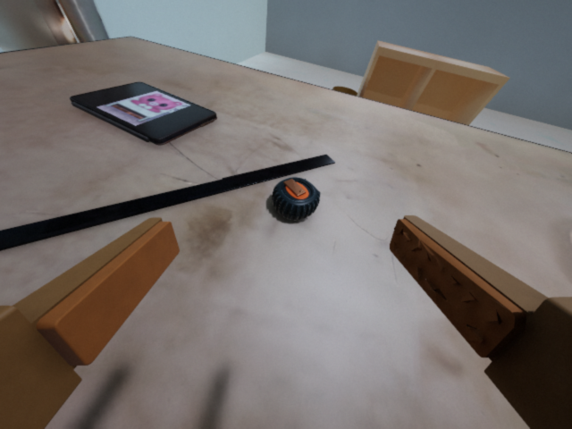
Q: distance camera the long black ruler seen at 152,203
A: About 27.5 cm
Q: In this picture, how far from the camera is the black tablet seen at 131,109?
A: About 40.6 cm
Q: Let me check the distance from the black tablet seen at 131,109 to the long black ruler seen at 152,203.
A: About 28.2 cm
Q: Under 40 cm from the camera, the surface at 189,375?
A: Yep
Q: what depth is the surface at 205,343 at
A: About 18.3 cm
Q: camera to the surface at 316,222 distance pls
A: About 30.1 cm
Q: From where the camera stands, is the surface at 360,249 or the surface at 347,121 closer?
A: The surface at 360,249
